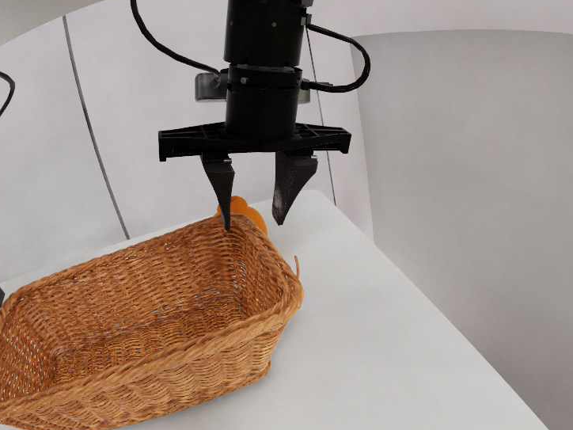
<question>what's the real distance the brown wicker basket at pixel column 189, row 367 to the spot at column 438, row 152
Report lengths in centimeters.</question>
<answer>39.9 centimetres</answer>
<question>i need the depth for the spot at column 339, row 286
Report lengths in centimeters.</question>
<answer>39.2 centimetres</answer>
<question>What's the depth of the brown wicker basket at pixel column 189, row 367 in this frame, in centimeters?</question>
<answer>22.9 centimetres</answer>
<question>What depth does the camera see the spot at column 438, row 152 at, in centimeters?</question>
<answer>44.7 centimetres</answer>
